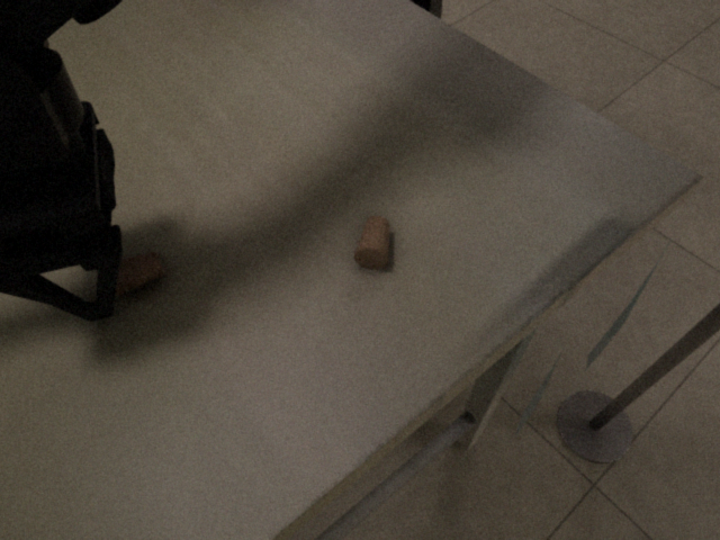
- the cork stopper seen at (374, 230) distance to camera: 0.343 m
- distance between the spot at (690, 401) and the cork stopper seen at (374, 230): 0.984 m
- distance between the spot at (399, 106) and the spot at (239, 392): 0.271 m
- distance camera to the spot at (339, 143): 0.416 m
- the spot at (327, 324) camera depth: 0.328 m
